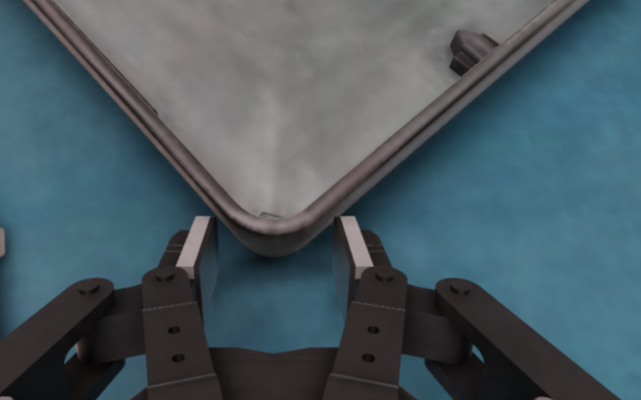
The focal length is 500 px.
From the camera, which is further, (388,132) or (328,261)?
(388,132)

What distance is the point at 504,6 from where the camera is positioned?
25.6 cm

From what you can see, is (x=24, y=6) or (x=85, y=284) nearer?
(x=85, y=284)

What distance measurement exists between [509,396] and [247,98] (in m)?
0.162

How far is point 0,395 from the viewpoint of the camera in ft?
0.290

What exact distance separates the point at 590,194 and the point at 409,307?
0.430 ft

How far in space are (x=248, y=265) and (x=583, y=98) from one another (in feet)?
0.560

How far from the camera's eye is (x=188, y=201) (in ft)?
0.671

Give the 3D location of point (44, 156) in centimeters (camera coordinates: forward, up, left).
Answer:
(20.7, 1.9, 12.0)

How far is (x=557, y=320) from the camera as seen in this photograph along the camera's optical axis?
19.7 cm

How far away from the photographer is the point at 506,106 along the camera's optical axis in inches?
9.28

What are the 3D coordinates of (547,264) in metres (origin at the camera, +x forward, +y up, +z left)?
(0.206, -0.026, -0.089)

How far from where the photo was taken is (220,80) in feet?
0.743

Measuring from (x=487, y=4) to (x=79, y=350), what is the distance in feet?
0.779

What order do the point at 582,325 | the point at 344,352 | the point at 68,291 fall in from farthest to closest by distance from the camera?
the point at 582,325
the point at 68,291
the point at 344,352

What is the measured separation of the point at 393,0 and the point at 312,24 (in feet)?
0.141

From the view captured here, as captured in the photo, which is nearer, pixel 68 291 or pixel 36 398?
pixel 36 398

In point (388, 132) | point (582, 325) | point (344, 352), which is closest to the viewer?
point (344, 352)

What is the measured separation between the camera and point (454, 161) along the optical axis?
22.2 centimetres

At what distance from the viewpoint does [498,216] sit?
0.213m

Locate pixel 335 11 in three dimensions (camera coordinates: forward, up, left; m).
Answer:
(0.248, 0.092, -0.007)

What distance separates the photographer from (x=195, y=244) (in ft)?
0.487
